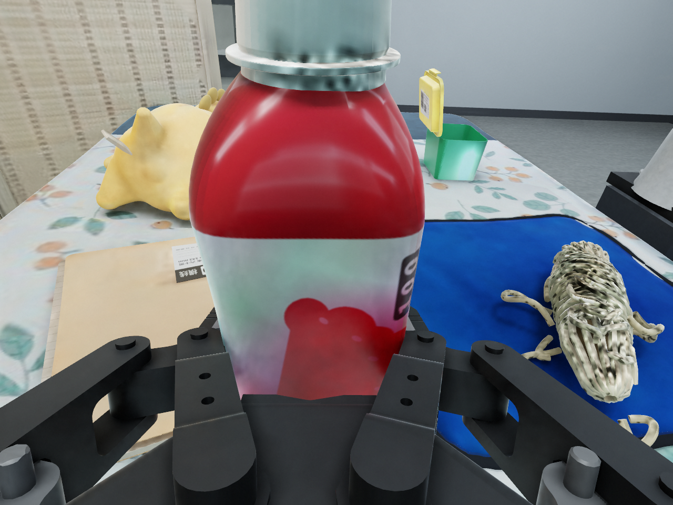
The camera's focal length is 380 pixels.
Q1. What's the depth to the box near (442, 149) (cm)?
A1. 53.1

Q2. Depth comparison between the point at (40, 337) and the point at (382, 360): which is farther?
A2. point at (40, 337)

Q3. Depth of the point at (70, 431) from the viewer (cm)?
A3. 8.1

